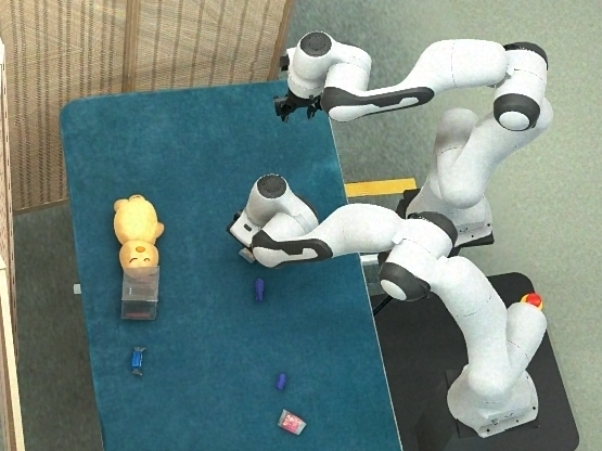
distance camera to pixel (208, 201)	4.51 m.
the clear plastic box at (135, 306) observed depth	4.27 m.
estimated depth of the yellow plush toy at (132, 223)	4.35 m.
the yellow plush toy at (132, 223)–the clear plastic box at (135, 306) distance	0.21 m.
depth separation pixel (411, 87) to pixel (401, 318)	1.11 m.
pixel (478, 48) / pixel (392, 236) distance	0.46 m.
